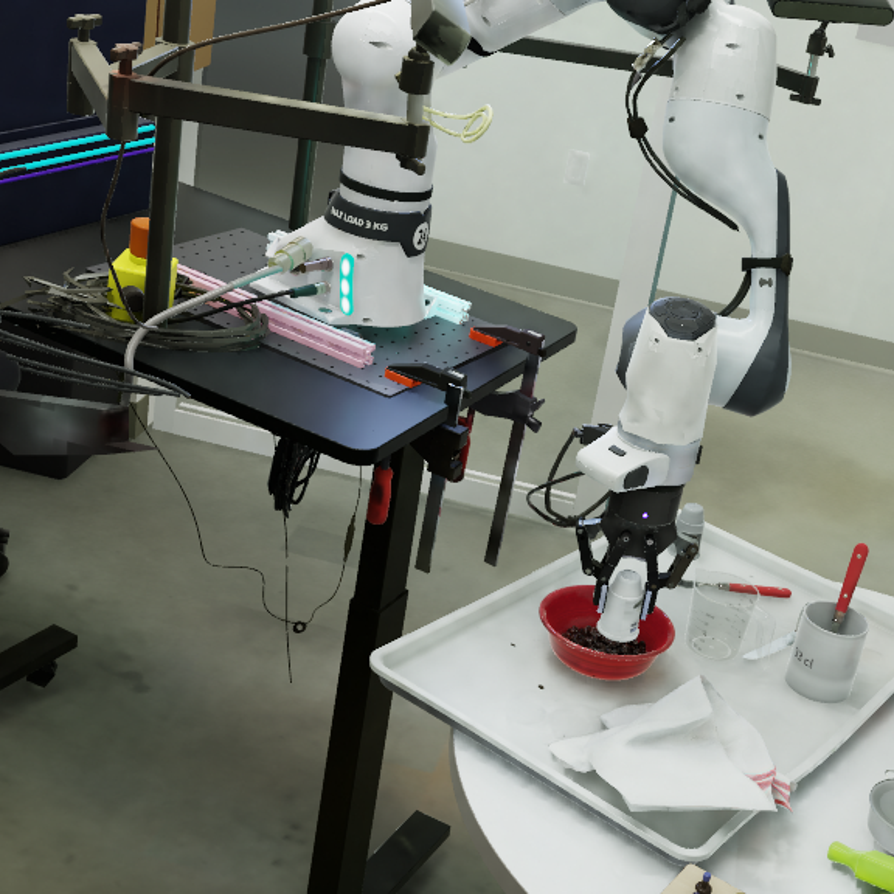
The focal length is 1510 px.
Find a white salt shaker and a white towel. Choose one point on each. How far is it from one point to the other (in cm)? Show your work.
White salt shaker: at (624, 601), depth: about 161.9 cm
White towel: at (675, 772), depth: about 150.7 cm
Offset in the image plane: about 16.6 cm
Depth offset = 161.9 - 150.7 = 11.2 cm
Distance = sqrt(offset in the image plane^2 + depth offset^2) = sqrt(16.6^2 + 11.2^2) = 20.0 cm
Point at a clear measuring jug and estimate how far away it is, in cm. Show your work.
Position in the image: (722, 609)
Edge pixels: (689, 611), (775, 625)
Size in the image = sqrt((775 - 689)^2 + (625 - 611)^2) = 87 px
True size: about 10.5 cm
Distance from the camera = focal length * true size / size in the image = 1510 * 10.5 / 87 = 182.2 cm
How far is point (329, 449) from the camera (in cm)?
158.4
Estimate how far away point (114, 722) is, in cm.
268.2
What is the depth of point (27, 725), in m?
2.630
